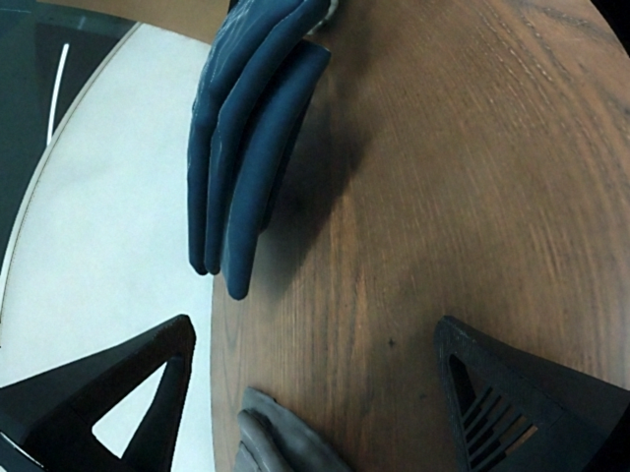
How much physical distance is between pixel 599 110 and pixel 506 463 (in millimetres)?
149

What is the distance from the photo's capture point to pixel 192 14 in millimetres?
568

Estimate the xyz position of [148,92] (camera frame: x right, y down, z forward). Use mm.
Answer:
(-384, -330, 514)

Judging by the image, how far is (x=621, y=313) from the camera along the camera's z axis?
0.060 metres

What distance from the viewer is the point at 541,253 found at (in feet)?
0.320

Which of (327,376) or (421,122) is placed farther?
(327,376)

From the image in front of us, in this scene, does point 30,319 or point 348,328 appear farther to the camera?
point 30,319

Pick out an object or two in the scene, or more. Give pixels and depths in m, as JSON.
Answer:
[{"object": "dark blue folded clothes", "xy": [254, 84], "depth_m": 0.120}]

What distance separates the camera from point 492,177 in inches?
4.92

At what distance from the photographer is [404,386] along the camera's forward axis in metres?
0.140

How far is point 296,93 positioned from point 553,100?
135 mm

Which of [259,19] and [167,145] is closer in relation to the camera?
[259,19]

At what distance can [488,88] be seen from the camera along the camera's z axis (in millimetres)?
131

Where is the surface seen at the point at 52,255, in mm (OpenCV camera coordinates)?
(-416, 30, 311)

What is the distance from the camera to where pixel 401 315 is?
0.156 meters

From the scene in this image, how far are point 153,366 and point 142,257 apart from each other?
0.422 m

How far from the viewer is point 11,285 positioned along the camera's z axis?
0.247 m

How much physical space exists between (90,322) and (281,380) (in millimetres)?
321
